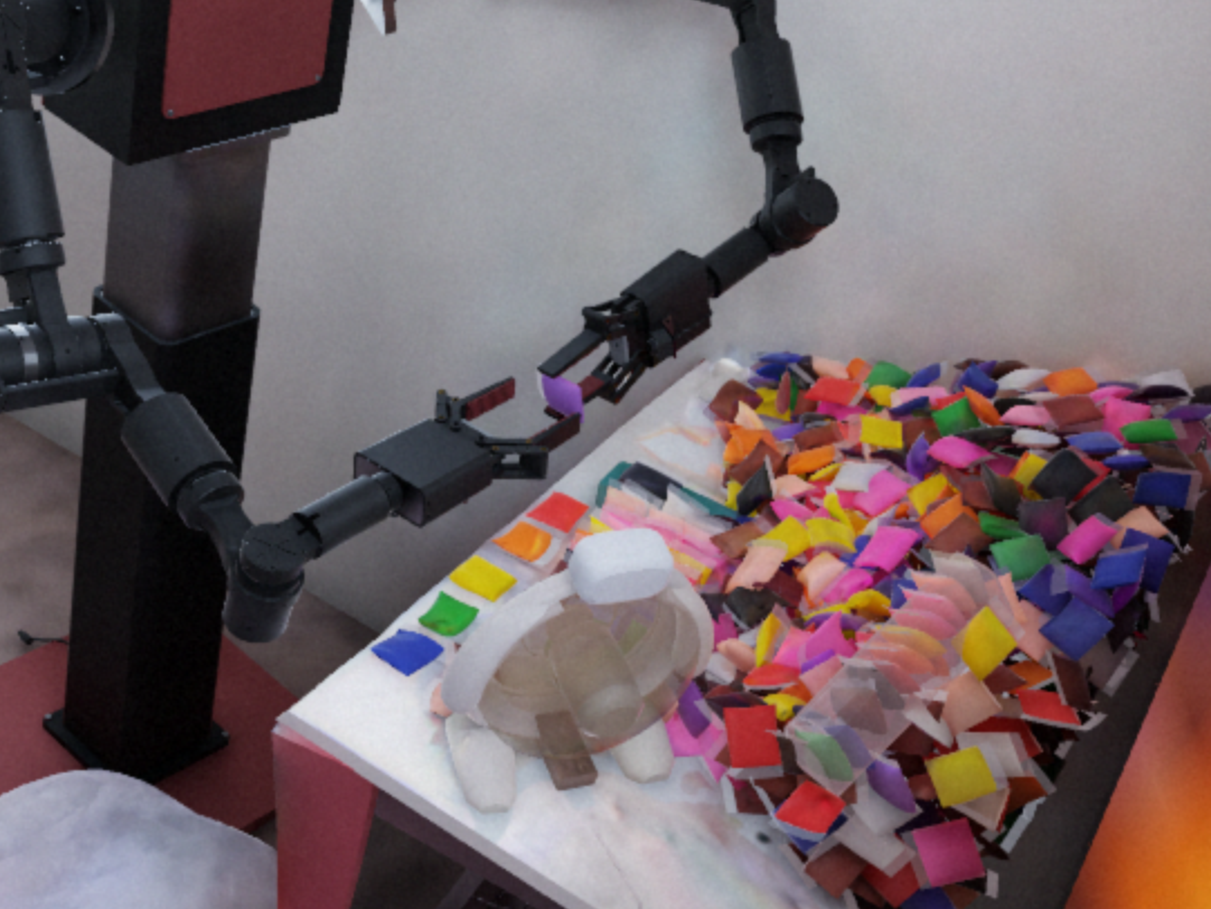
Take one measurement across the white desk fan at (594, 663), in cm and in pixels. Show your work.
Physical size: about 26.9 cm
Edges: (441, 694), (713, 640)
Size in the image = sqrt((713 - 441)^2 + (694 - 640)^2) = 277 px
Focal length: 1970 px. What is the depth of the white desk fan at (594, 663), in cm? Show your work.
Depth = focal length * physical size / size in the image = 1970 * 26.9 / 277 = 191.3 cm
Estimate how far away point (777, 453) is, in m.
2.344
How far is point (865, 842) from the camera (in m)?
1.820
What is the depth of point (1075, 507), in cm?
209.8
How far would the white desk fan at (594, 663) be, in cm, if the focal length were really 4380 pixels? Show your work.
Depth = focal length * physical size / size in the image = 4380 * 26.9 / 277 = 425.4 cm
